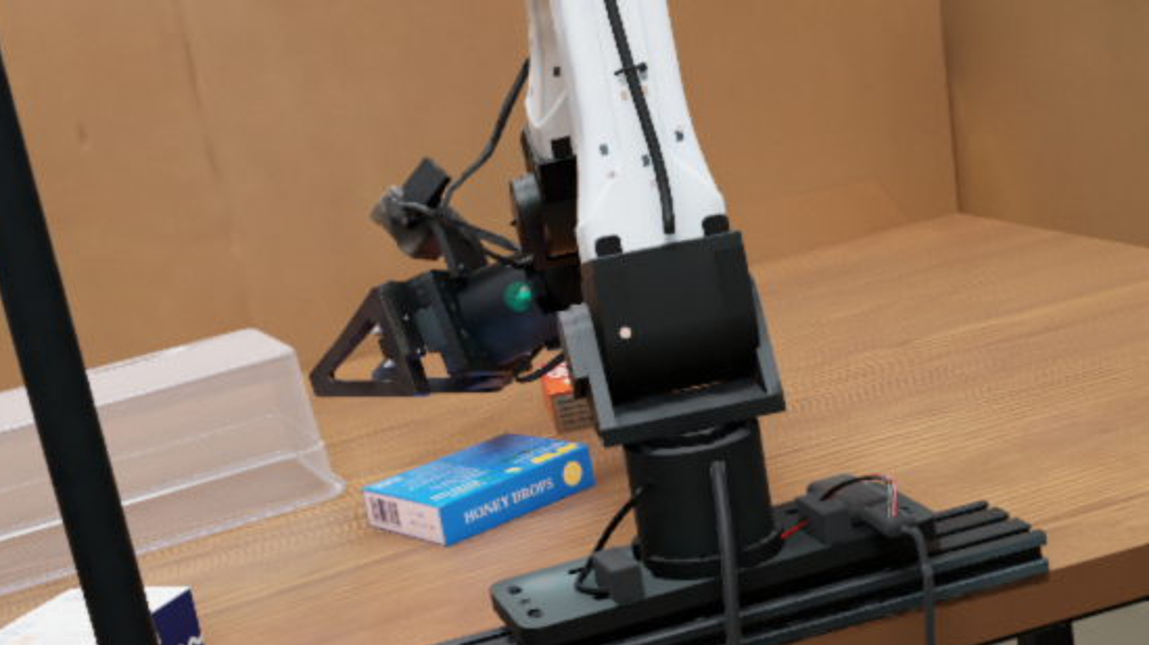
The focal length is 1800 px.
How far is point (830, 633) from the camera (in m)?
0.815
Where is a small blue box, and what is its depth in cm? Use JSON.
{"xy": [483, 476], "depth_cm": 105.7}
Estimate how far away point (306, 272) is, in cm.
152.3
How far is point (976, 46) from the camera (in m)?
1.567
